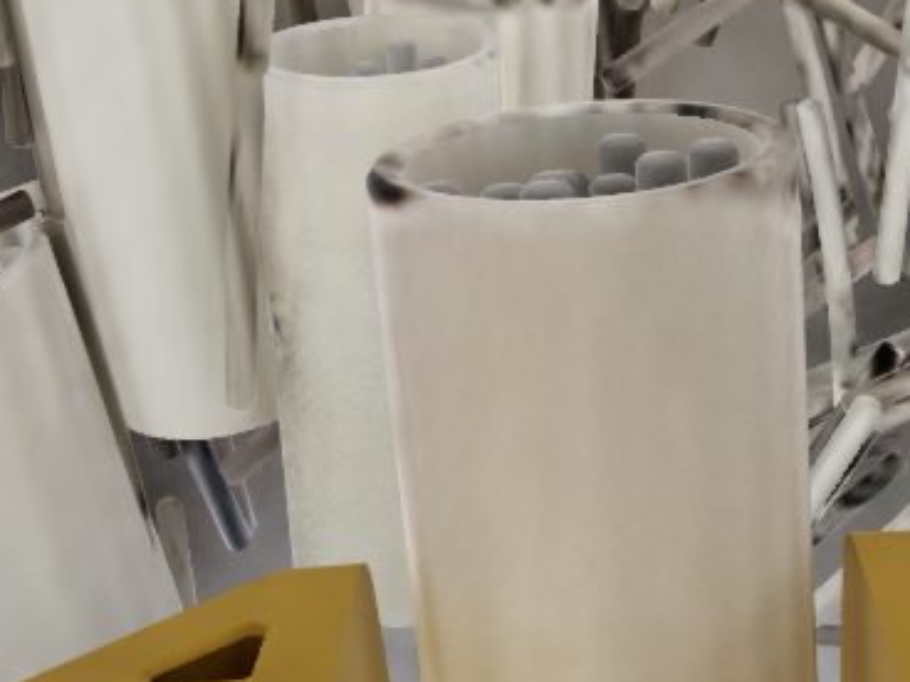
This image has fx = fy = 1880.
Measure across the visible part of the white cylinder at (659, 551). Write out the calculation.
Physical size ≈ 2.0 cm
Edge pixels: (408, 561), (813, 546)
Size in pixels = √((813 − 408)² + (561 − 546)²) = 405 px
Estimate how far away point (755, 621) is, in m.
0.088
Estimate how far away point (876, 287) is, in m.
0.207
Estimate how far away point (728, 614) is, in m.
0.087
